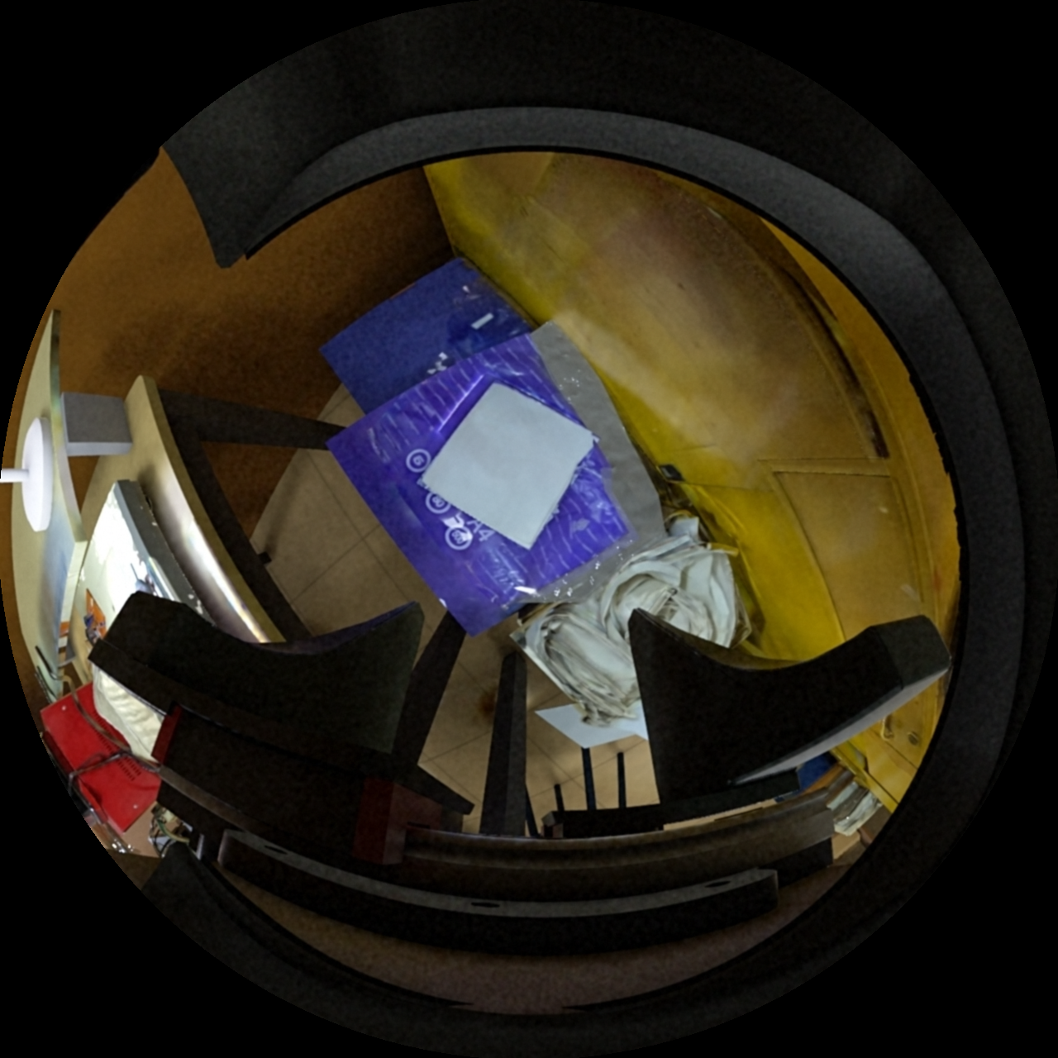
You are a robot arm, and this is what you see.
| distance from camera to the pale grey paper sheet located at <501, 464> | 54.4 cm |
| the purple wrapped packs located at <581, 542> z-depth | 55.9 cm |
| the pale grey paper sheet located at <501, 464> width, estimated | 19.4 cm |
